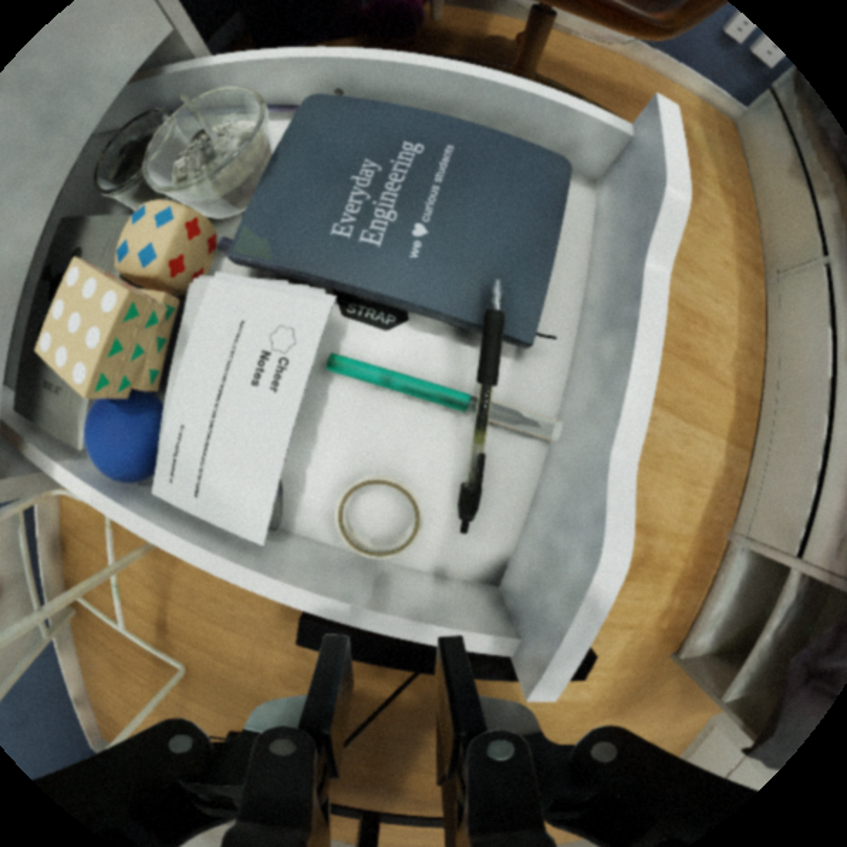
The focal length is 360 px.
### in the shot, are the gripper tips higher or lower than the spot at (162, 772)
higher

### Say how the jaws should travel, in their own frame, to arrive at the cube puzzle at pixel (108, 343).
left 5.3 in / up 4.1 in / forward 1.7 in

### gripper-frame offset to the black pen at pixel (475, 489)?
right 1.7 in / up 1.1 in / forward 4.0 in

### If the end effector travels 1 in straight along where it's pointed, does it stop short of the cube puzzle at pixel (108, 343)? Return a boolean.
true

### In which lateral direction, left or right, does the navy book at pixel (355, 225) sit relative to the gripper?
left

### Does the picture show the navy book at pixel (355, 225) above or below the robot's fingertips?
above

